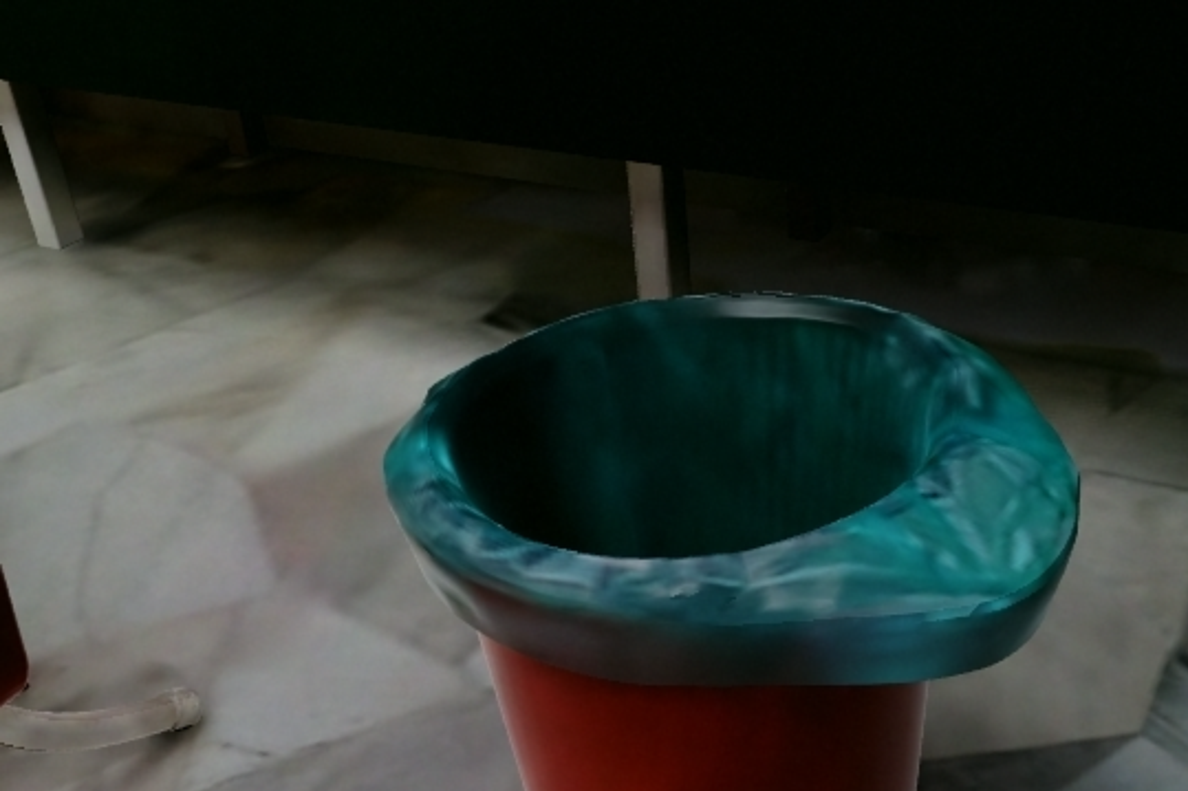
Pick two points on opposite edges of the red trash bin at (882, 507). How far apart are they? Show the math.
Actual span ~ 28.3 cm
Opposite edges: (502, 717), (1077, 468)
Span in pixels = sqrt((1077 - 502)**2 + (717 - 468)**2) = 627 px
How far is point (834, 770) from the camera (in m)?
0.666
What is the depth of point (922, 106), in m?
0.976
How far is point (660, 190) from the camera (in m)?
1.212
